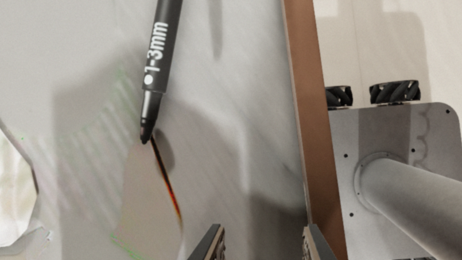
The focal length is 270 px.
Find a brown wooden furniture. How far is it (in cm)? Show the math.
Position in the image: (314, 182)
Edges: (294, 107), (327, 103)
Size in the image = √((327 − 294)² + (107 − 103)²) = 33 px
Physical size ≈ 2.2 cm
Distance = focal length × physical size / size in the image = 270 × 2.2 / 33 = 18.0 cm
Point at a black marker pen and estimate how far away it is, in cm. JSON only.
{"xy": [159, 64], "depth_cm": 17.7}
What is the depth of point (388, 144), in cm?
88.5
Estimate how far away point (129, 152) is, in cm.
18.9
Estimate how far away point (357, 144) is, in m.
0.885
